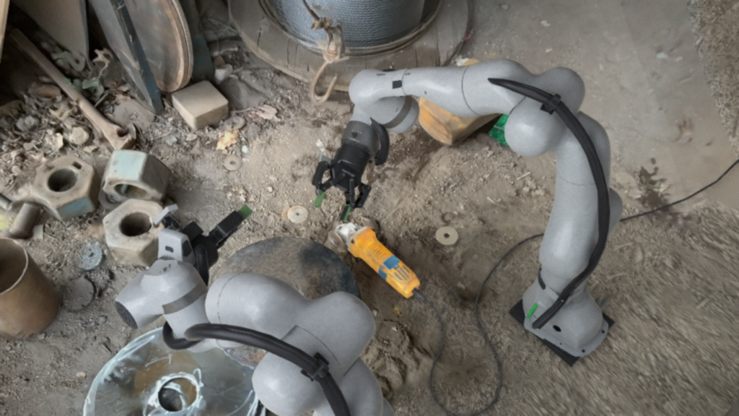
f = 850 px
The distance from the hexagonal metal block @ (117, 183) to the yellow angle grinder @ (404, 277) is 78 cm.
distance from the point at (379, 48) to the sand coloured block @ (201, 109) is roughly 58 cm
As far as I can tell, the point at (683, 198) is 239 cm from the camera.
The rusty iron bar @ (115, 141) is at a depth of 238 cm.
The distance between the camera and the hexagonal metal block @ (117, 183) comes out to 221 cm.
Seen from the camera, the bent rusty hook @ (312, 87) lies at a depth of 244 cm.
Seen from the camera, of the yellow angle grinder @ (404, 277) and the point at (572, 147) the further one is the yellow angle grinder @ (404, 277).
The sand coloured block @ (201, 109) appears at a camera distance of 245 cm.
